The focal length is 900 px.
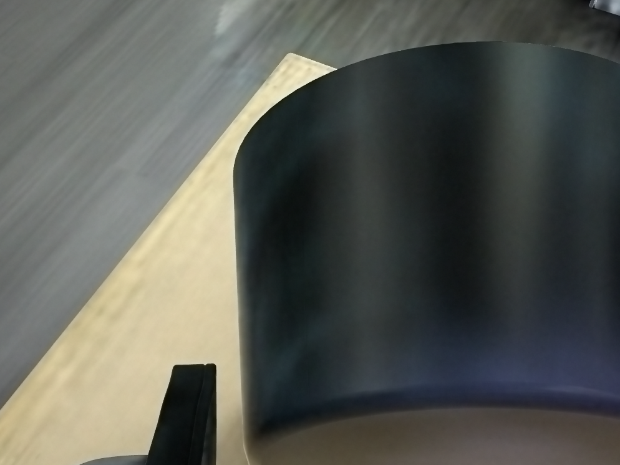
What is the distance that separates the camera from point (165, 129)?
1549 mm

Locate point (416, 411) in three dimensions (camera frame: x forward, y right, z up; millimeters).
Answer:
(131, 16, -26)

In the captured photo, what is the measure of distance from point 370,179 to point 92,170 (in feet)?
4.601

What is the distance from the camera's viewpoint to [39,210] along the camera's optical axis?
1.440m

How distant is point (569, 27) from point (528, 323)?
1.707 metres

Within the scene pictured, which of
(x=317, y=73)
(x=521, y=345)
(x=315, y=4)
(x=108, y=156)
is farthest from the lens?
(x=315, y=4)

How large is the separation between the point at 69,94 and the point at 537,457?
1552 mm

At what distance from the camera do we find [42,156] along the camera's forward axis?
1.510 meters

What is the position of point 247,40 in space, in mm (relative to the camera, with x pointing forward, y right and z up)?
(1693, -118, 365)

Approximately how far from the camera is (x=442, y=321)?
131mm

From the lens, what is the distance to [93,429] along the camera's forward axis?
29.1 centimetres

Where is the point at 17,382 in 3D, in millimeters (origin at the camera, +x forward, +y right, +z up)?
(1253, -408, -209)

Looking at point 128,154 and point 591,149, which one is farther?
point 128,154

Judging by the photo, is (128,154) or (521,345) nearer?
(521,345)

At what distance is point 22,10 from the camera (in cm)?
174.2

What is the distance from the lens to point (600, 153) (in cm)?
14.3

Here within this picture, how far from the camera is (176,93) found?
1.604 metres

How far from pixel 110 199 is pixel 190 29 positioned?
1.424ft

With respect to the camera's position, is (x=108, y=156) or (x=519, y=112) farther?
(x=108, y=156)

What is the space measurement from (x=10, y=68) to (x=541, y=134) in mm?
1637

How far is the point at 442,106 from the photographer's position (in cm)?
14.4

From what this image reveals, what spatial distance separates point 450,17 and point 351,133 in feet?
5.448

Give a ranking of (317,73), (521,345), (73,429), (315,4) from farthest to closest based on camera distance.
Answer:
(315,4)
(317,73)
(73,429)
(521,345)
